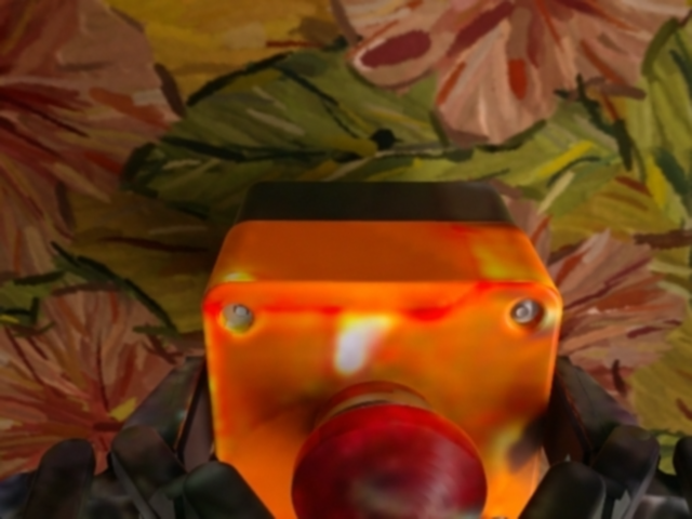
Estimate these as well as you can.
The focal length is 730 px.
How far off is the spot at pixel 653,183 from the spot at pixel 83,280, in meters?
0.195 m.

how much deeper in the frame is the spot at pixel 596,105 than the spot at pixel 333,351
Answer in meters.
0.071 m.

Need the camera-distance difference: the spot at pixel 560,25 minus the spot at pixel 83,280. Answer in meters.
-0.039 m.

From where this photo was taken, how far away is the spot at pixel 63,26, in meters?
0.218 m.

